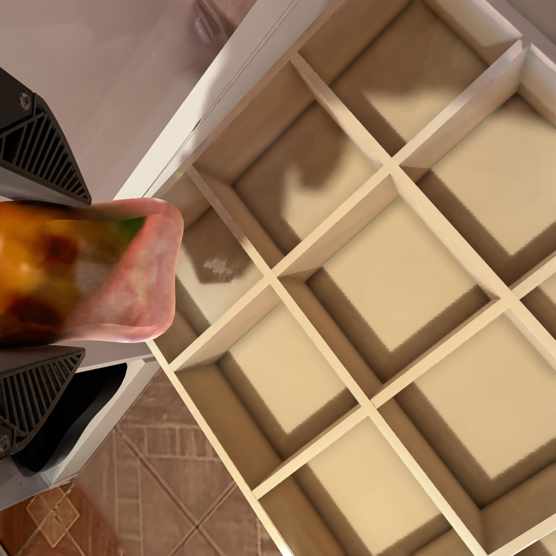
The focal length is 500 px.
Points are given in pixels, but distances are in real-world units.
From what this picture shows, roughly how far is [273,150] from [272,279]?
8.8cm

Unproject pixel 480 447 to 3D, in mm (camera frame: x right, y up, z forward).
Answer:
(95, -80, 238)

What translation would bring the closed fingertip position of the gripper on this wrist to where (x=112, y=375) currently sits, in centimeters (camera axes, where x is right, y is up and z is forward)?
(-35.6, -26.0, 114.8)

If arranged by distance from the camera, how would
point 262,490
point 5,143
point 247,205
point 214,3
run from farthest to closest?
point 214,3 > point 247,205 > point 262,490 > point 5,143

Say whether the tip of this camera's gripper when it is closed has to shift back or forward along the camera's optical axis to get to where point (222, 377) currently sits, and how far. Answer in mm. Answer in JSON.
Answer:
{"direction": "forward", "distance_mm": 98}

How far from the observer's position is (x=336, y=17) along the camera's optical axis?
0.226 meters

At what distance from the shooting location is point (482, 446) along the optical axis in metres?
0.237

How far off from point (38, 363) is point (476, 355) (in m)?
0.189

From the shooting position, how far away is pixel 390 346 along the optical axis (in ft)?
0.835

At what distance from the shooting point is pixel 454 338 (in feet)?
0.658

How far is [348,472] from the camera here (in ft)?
0.854

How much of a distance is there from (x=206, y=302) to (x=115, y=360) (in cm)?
101.4

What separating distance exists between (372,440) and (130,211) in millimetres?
163

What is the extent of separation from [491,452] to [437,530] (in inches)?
1.84

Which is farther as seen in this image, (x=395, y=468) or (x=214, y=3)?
(x=214, y=3)

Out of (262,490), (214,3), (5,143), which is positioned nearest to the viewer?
(5,143)

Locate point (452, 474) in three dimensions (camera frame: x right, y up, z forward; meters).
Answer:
(0.084, -0.094, 0.241)

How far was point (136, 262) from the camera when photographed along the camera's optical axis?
19.8 centimetres

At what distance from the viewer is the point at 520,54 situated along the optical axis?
7.66 inches

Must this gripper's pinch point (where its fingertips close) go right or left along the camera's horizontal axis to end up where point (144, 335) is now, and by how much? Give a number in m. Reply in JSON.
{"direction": "right", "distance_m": 0.027}

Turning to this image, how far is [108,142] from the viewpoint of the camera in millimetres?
1175

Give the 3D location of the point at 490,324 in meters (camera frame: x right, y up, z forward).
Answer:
(0.100, -0.022, 0.238)

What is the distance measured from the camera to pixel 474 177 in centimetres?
24.2

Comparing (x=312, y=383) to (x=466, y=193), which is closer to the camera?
(x=466, y=193)

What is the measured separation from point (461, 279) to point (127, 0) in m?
0.966

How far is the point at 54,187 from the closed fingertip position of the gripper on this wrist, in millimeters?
43
